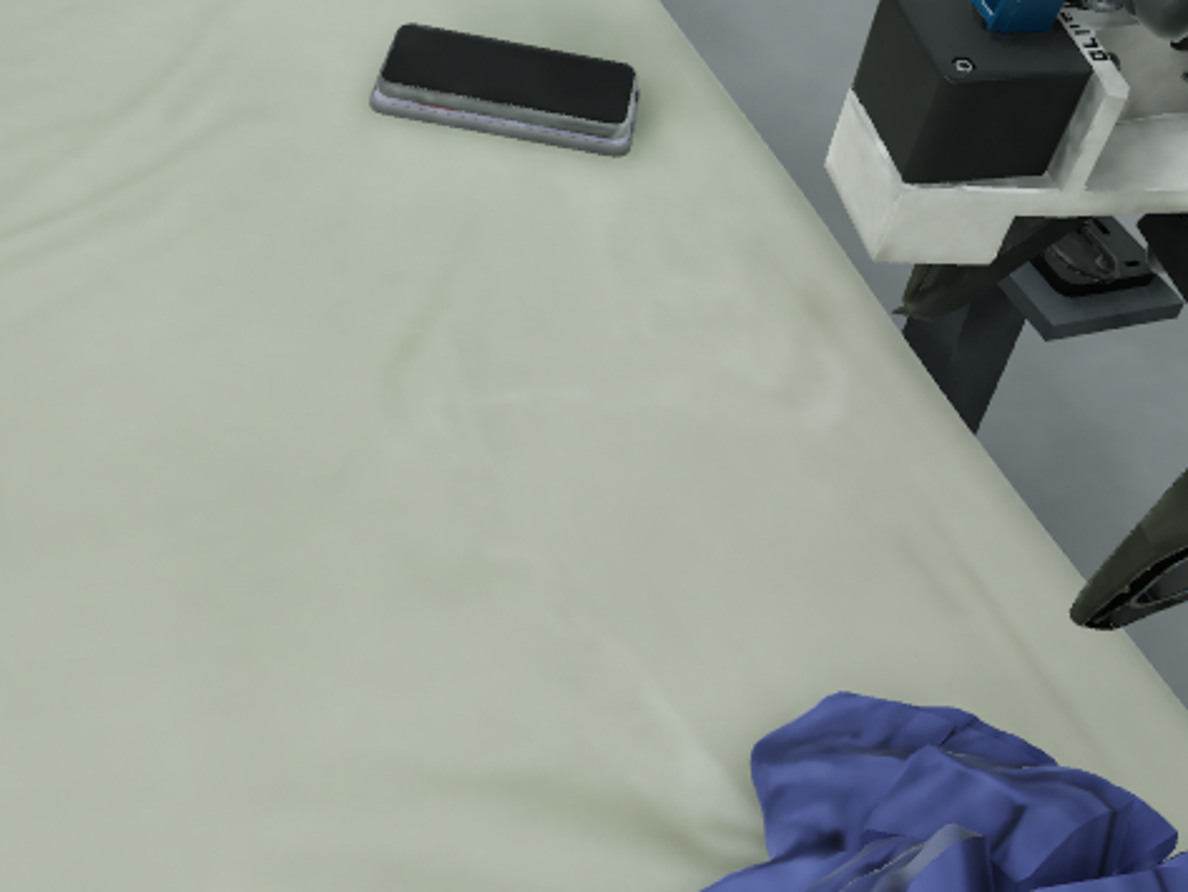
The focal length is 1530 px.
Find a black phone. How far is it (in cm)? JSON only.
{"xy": [588, 111], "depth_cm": 93.1}
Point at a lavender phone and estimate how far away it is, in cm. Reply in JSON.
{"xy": [435, 114], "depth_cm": 92.5}
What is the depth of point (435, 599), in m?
0.668
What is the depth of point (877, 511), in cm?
74.9
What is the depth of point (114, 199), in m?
0.836
